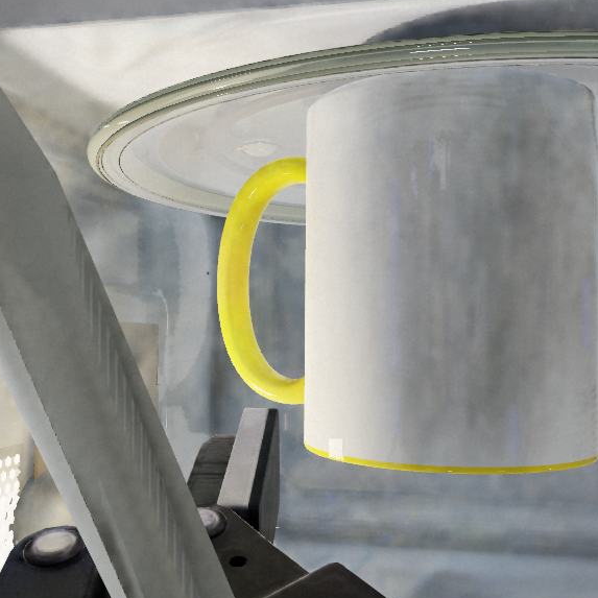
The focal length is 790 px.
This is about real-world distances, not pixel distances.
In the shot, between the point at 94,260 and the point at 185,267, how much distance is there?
0.104m

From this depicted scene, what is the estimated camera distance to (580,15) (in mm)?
188

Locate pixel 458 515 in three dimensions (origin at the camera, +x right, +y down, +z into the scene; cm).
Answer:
(8.6, 11.7, 42.7)

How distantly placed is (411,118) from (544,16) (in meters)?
0.040

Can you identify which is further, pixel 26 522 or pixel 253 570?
pixel 26 522

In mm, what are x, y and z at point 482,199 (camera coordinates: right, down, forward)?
(43, -23, 184)

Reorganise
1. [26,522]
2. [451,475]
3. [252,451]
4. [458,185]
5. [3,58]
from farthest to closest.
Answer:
1. [451,475]
2. [26,522]
3. [3,58]
4. [458,185]
5. [252,451]

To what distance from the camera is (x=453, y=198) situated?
185mm

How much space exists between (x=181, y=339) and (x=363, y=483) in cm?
13.4

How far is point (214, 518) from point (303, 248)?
14.06 inches

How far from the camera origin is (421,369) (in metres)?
0.185

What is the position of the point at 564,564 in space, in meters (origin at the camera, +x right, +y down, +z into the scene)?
(0.132, 0.132, 0.392)

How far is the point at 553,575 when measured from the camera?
37.3 centimetres

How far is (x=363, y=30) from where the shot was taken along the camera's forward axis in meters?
0.197

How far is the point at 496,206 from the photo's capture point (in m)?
0.184

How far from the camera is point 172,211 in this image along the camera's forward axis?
393mm

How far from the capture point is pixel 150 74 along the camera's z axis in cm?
23.0

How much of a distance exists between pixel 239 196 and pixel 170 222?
145 mm

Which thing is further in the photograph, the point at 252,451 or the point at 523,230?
the point at 523,230

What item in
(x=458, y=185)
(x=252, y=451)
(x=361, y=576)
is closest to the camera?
(x=252, y=451)

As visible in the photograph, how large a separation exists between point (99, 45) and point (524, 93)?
0.351 ft

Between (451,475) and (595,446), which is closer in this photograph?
(595,446)

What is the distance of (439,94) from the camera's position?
186mm
